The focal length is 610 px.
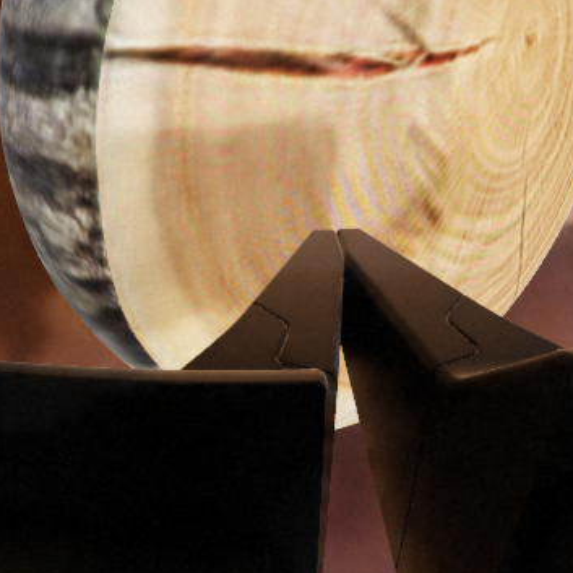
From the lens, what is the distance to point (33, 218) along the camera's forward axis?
0.679ft

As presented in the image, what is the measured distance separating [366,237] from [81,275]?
13.1cm

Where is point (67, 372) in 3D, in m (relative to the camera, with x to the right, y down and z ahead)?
(-0.013, 0.005, 0.034)

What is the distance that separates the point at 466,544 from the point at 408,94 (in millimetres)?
199

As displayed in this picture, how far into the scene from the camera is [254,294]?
0.226 meters

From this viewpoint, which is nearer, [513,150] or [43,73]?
[43,73]

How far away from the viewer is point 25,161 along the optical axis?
0.628ft

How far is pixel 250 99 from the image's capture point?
0.183m

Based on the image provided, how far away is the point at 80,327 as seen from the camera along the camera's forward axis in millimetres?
291

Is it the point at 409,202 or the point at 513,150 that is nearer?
the point at 409,202

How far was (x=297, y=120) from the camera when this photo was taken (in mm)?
198

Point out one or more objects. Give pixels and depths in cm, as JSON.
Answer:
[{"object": "round log print cushion", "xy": [327, 47], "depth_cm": 19.0}]

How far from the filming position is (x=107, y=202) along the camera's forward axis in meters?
0.178

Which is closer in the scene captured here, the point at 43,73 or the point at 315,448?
the point at 315,448

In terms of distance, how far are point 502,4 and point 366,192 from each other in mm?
106

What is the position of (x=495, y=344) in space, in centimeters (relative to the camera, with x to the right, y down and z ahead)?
(2.2, 0.7, 6.2)

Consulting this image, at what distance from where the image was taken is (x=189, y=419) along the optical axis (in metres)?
0.035

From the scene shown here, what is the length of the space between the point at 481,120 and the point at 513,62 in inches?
1.33
